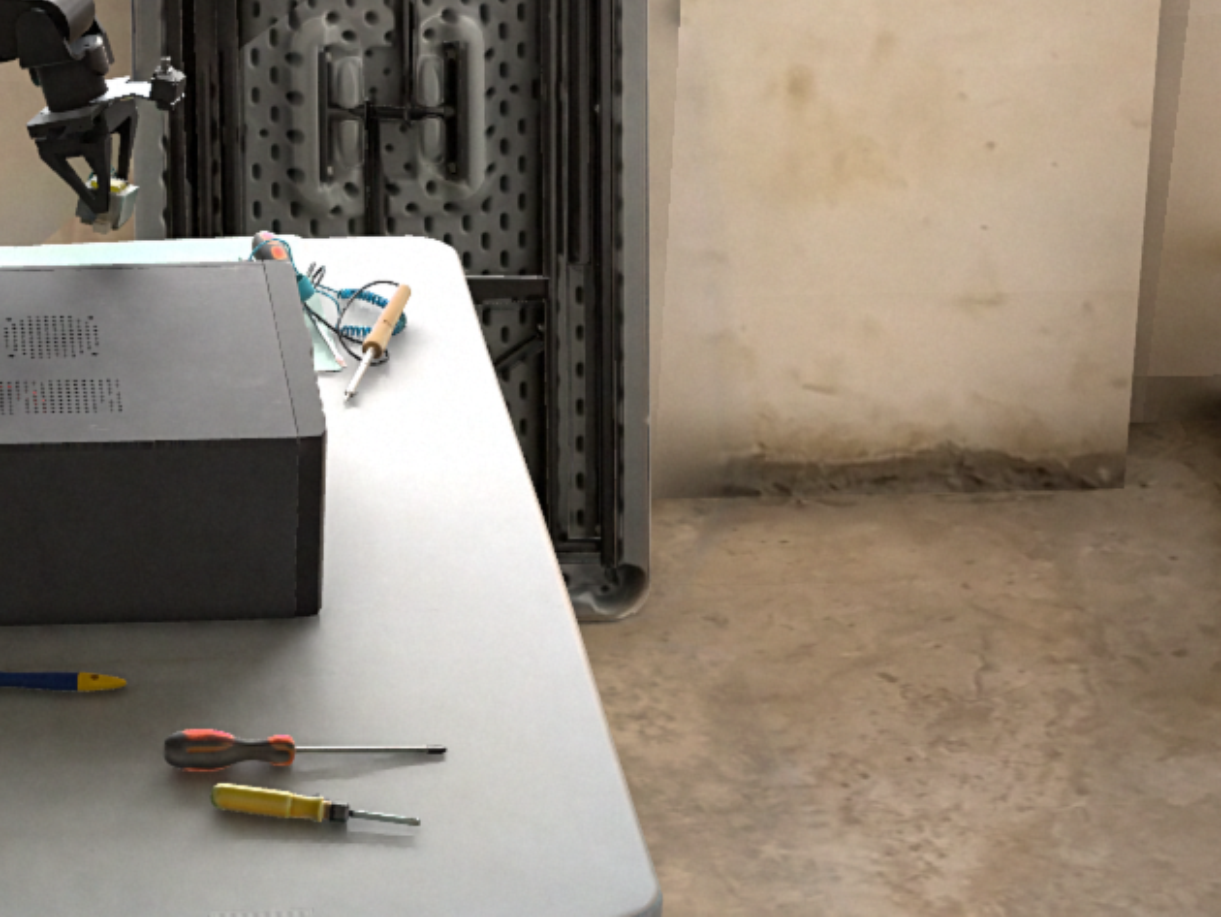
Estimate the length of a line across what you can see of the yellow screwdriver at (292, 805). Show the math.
Real size ~ 16.5 cm
Edge pixels: (209, 794), (420, 824)
Size in the image = sqrt((420 - 209)**2 + (824 - 794)**2) = 213 px
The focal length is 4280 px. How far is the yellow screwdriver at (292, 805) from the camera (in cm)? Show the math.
Distance = focal length * real size / size in the image = 4280 * 16.5 / 213 = 331.5 cm
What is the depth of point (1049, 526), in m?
5.27
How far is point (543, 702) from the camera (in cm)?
348.3
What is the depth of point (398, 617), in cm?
360.6
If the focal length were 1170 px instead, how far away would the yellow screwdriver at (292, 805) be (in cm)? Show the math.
Distance = focal length * real size / size in the image = 1170 * 16.5 / 213 = 90.6 cm
